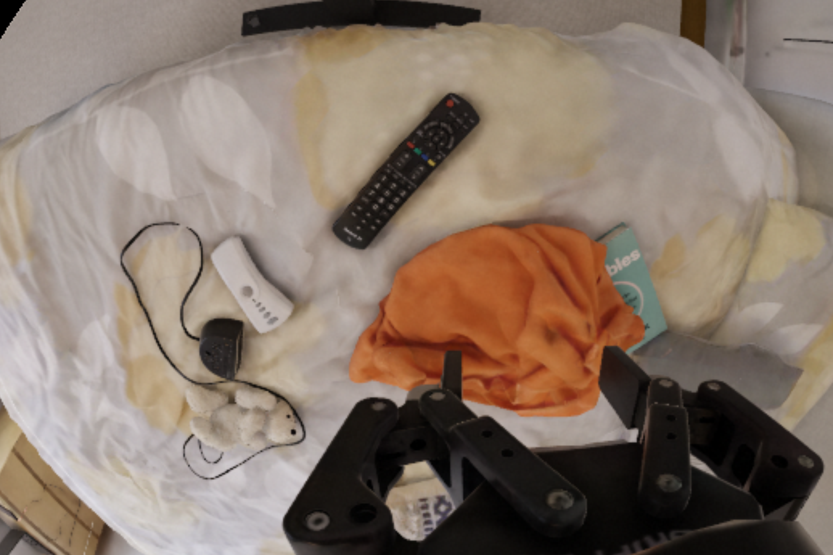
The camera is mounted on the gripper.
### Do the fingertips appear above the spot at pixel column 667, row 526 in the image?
Yes.

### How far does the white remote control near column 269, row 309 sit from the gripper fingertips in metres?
Around 0.384 metres, I'd say.

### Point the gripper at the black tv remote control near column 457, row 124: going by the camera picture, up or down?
Up, in the image.

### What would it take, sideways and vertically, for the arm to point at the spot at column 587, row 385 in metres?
0.128 metres right and 0.147 metres down, roughly.

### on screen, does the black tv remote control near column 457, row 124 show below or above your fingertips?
The black tv remote control near column 457, row 124 appears above the fingertips in the picture.

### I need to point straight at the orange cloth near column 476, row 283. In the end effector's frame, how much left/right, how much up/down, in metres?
Shift 0.014 metres left and 0.022 metres down.

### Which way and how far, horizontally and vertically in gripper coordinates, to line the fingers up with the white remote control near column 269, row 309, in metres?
You'd move 0.278 metres left and 0.054 metres down.

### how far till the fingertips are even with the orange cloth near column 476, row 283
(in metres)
Estimated 0.252 metres.

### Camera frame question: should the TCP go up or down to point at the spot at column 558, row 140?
The gripper should go up.

